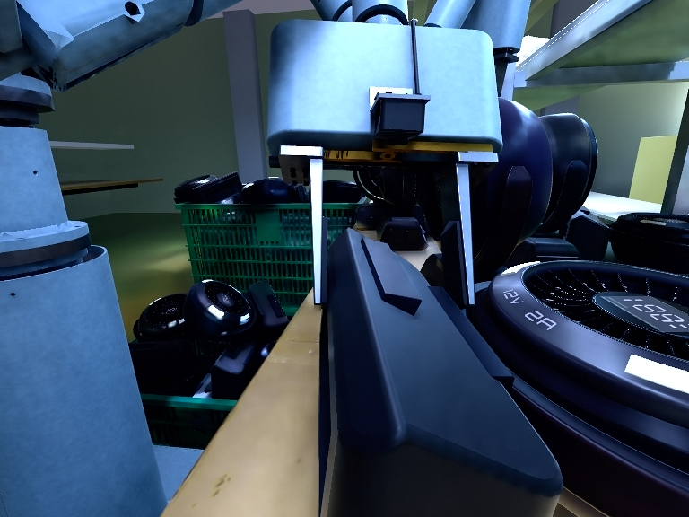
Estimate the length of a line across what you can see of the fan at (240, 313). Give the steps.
Actual size ≈ 26.9 cm
Edge pixels: (183, 313), (285, 313)
Apparent size = 285 − 183 = 102 px
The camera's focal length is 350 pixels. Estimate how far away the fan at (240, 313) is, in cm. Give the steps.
Depth = focal length × actual size ÷ apparent size = 350 × 26.9 ÷ 102 = 92.3 cm
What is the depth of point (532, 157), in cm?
32.0
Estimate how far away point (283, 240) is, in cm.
129.2
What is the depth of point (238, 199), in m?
1.391
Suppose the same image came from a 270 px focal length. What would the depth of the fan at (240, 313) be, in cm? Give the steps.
Depth = focal length × actual size ÷ apparent size = 270 × 26.9 ÷ 102 = 71.2 cm
